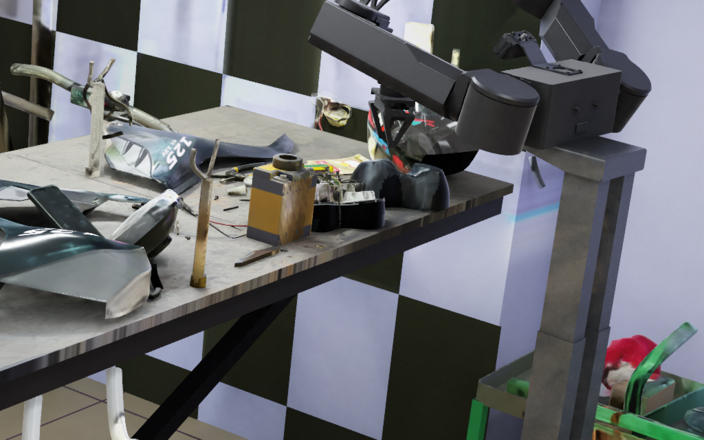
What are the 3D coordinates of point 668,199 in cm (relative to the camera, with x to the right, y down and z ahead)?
(78.2, -5.2, 414.0)

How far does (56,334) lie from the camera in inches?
99.10

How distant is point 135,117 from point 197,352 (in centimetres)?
119.3

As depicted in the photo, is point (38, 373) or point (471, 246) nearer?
point (38, 373)

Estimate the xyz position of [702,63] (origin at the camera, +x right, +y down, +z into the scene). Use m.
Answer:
(0.844, -0.376, 4.027)

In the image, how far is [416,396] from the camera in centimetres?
435.8

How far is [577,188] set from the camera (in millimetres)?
2944

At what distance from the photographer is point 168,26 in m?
4.567

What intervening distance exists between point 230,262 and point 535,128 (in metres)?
0.581

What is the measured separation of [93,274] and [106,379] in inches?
6.72

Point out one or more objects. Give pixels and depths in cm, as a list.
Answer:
- yellow grey battery (291, 200): 305.2 cm
- wire stripper pliers (229, 175): 344.3 cm
- round headlight (148, 227): 277.3 cm
- dark side panel (64, 271): 258.0 cm

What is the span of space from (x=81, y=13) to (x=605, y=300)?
218.8 cm

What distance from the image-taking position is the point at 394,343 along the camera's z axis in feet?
14.315

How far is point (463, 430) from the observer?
14.109ft

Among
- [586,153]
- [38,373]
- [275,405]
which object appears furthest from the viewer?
[275,405]

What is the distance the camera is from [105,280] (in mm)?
2602

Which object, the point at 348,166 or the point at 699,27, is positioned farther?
the point at 699,27

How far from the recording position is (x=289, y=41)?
171.83 inches
